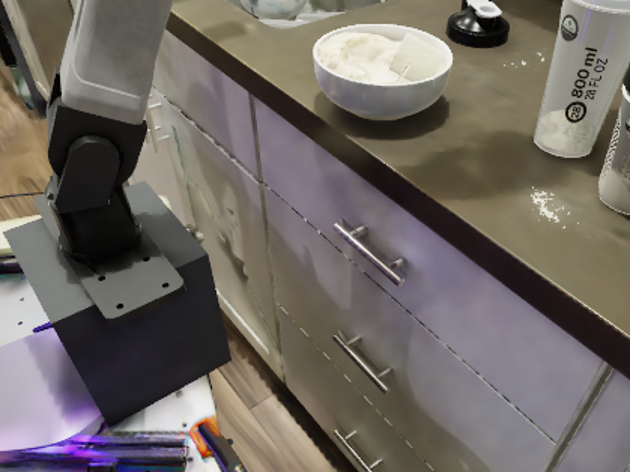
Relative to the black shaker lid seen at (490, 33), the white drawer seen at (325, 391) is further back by 29.5 cm.
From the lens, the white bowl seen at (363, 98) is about 64.2 cm away.
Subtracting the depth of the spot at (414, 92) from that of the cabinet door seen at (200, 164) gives 56.7 cm.
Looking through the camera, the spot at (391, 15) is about 94.8 cm away.
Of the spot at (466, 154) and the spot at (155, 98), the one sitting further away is the spot at (155, 98).
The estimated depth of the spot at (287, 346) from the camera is 121.9 cm.
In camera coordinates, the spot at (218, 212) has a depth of 123.8 cm.
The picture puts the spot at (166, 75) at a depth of 113.2 cm.
